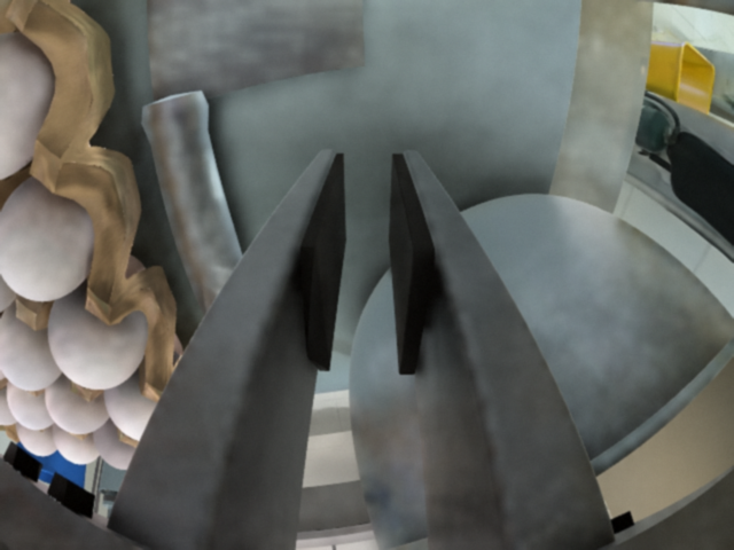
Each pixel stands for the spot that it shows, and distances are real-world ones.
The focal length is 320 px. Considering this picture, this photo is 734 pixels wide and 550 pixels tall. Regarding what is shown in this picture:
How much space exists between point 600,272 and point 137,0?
0.589 ft

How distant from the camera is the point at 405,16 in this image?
90 millimetres

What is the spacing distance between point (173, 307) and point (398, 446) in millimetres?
112

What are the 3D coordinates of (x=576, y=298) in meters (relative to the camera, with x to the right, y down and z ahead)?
(0.054, 0.006, 0.070)

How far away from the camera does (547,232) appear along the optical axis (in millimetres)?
91

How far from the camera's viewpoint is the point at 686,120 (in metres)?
0.50

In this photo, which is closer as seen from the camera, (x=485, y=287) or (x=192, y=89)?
(x=485, y=287)

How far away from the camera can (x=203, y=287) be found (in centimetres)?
12.5

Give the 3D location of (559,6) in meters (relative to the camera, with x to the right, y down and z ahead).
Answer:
(0.088, -0.123, 0.088)

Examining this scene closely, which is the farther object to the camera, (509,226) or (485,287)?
(509,226)

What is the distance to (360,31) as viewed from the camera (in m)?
0.09

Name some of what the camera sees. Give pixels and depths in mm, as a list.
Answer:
- white egg (94, 352): 78 mm

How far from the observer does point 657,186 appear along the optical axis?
0.67 metres

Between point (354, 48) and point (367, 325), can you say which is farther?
point (367, 325)

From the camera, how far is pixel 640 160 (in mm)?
719

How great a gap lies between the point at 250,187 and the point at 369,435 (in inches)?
4.18

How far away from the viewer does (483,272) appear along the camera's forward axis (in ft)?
0.12

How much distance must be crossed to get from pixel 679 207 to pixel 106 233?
3.769 ft
